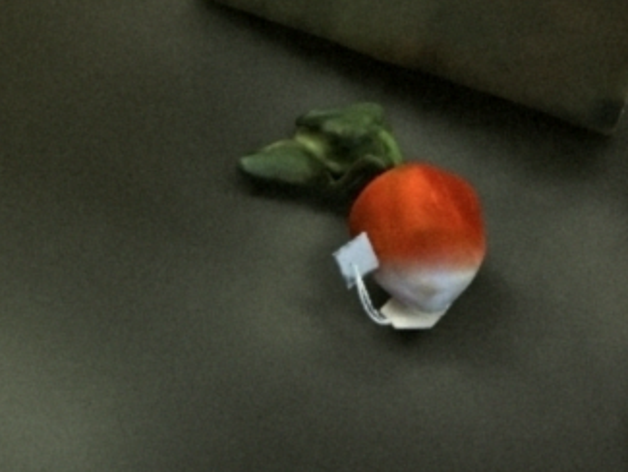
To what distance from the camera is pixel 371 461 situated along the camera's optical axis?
21.35 inches

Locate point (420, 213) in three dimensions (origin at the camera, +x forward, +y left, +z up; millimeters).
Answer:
(575, -60, 13)

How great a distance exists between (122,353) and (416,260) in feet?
0.577

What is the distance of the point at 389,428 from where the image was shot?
55.8cm

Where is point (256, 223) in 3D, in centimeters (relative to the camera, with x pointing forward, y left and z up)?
(65.7, 3.8, 0.8)

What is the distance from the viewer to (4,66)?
2.441 ft

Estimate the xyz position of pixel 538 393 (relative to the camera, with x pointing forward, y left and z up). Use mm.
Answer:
(586, -128, -90)

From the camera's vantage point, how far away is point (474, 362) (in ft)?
1.958

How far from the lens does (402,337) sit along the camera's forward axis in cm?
60.4

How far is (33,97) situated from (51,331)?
218 millimetres

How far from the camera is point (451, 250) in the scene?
58.3 cm

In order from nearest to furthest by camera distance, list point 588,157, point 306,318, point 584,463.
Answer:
point 584,463 → point 306,318 → point 588,157

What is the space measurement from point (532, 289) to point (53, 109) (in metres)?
0.355

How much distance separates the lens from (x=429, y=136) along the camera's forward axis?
0.737 meters

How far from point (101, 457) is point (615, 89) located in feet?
1.447

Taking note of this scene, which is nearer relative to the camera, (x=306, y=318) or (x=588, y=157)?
(x=306, y=318)

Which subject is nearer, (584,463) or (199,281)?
(584,463)

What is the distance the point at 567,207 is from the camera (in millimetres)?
699

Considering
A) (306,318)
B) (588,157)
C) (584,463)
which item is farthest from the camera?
(588,157)

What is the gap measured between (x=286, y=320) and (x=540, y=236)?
0.187m

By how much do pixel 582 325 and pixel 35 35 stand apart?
0.459m

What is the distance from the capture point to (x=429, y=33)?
76.2 centimetres

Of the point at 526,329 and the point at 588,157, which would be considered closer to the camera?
the point at 526,329
